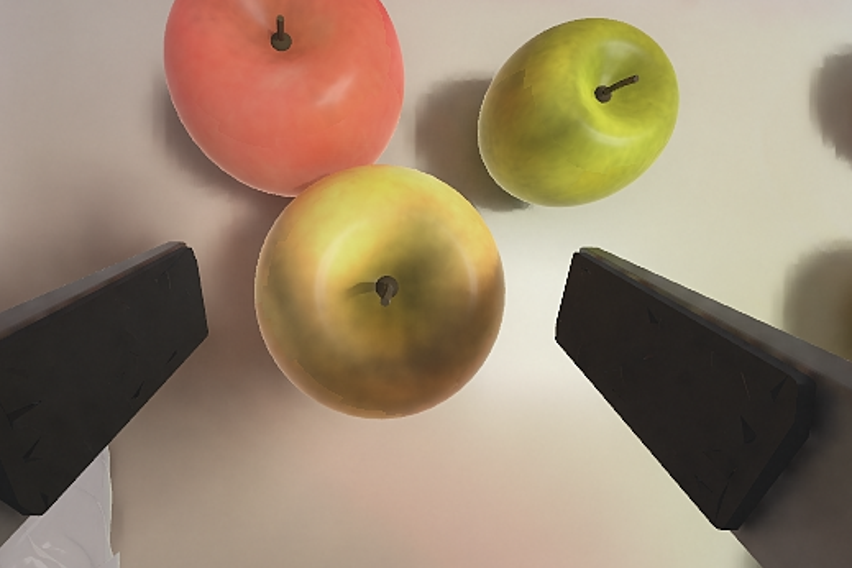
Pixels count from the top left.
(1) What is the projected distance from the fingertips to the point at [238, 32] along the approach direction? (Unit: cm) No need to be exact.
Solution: 3 cm
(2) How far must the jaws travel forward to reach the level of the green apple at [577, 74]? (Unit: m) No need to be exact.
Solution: 0.04 m
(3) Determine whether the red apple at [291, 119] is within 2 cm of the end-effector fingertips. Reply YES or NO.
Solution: NO
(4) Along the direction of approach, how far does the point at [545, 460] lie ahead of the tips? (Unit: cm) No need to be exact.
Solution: 4 cm
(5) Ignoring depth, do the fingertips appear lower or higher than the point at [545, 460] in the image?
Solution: higher
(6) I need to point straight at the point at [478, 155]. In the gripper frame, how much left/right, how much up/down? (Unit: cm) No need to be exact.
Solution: right 4 cm, up 3 cm
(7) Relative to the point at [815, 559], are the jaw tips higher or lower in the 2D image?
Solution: higher
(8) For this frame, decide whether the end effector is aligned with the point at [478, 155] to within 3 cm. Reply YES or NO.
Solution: NO
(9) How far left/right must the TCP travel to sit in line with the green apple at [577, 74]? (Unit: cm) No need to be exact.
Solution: right 6 cm
